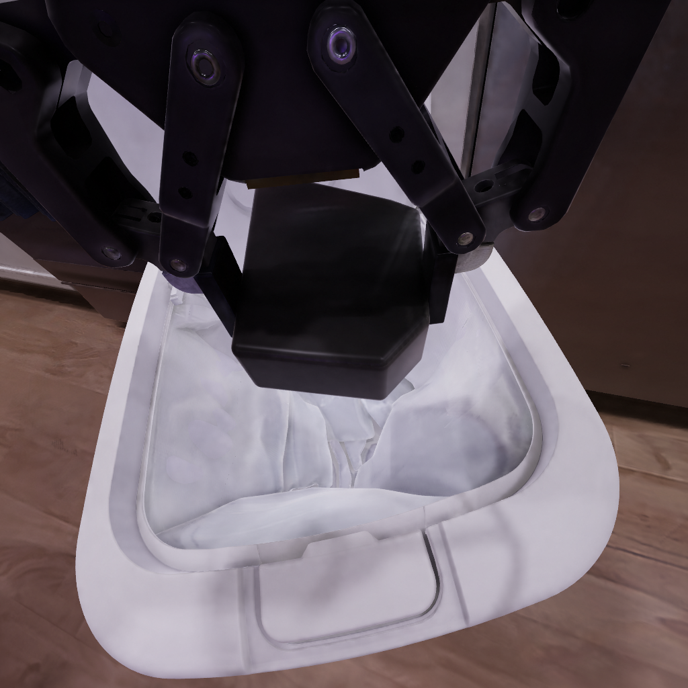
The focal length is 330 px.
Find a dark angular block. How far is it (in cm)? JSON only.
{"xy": [312, 281], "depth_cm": 13.1}
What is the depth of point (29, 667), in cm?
63.2
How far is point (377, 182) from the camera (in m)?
0.31
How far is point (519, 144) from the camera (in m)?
0.10
